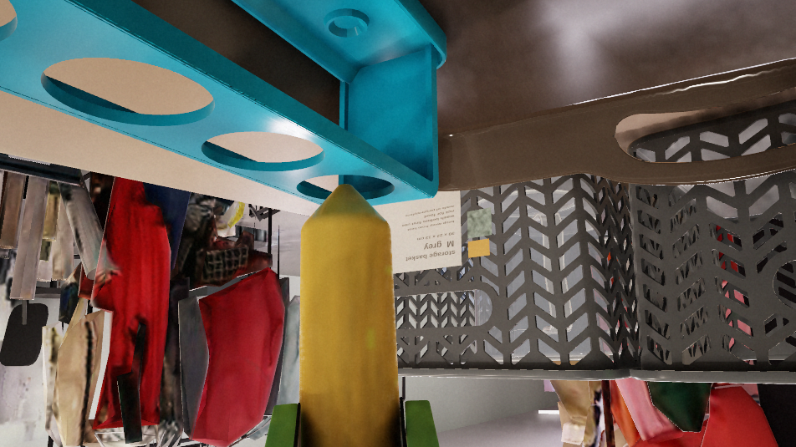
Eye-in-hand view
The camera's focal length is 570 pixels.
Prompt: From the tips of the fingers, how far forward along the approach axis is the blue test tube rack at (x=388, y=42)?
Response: 6.9 cm forward.

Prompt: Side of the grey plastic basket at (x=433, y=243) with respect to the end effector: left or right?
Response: I'm going with right.

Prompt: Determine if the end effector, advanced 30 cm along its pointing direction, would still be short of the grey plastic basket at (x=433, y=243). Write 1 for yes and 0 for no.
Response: 0

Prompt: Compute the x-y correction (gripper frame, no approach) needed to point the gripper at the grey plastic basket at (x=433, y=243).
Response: You'd move 5.6 cm right and 1.8 cm down.

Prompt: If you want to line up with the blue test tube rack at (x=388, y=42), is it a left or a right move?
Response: Going by the photo, right.

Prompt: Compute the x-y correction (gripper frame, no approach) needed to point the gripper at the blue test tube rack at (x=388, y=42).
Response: It's 1.4 cm right and 10.5 cm up in the gripper's frame.

